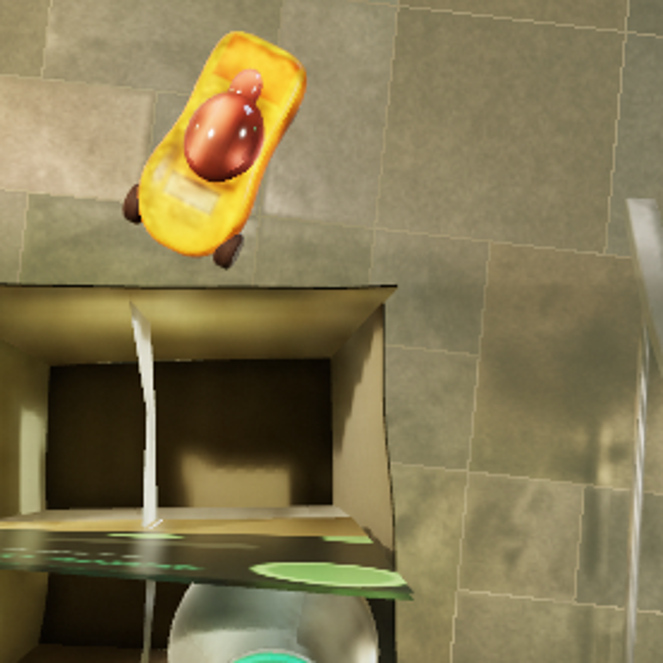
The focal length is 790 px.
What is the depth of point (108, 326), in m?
0.22
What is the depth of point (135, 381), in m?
0.28
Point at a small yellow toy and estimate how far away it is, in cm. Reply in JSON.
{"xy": [252, 113], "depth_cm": 26.5}
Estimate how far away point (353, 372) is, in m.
0.23
